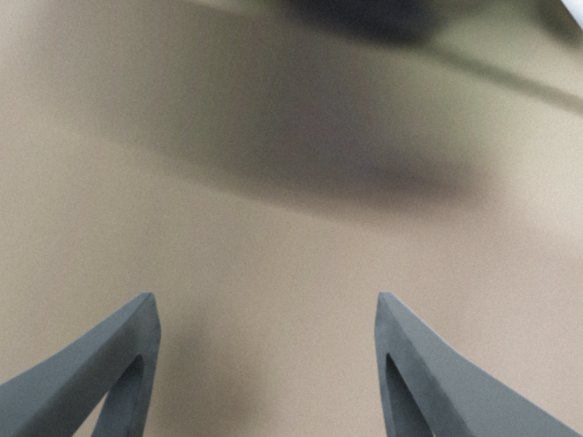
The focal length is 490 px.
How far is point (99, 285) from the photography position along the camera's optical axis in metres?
0.547

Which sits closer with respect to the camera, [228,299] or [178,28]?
[228,299]

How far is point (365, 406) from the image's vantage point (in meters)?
0.508

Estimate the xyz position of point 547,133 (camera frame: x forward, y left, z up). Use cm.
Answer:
(59.3, -31.2, 10.4)

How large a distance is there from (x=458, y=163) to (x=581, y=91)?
18.8 centimetres

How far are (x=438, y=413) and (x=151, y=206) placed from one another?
534mm

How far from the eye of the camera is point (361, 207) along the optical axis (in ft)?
1.867

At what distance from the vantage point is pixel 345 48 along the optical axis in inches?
24.77

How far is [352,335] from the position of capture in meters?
0.529

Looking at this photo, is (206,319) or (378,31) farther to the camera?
(378,31)

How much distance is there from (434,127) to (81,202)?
0.434 meters

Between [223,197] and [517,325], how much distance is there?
0.360m

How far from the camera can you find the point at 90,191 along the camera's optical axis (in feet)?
1.897

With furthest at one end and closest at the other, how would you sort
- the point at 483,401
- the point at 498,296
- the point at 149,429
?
the point at 498,296 > the point at 149,429 > the point at 483,401

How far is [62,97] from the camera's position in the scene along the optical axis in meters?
0.614

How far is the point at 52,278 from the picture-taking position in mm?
550

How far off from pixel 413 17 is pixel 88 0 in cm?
43.4

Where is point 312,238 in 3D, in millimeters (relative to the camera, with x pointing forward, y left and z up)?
(560, -24, -23)

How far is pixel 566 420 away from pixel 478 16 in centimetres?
49.6

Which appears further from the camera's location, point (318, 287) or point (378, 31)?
point (378, 31)

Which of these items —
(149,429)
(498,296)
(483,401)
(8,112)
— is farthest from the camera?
(8,112)

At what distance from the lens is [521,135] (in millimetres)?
593

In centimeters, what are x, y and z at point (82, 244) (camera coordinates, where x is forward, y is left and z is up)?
(56.0, 24.2, -3.0)
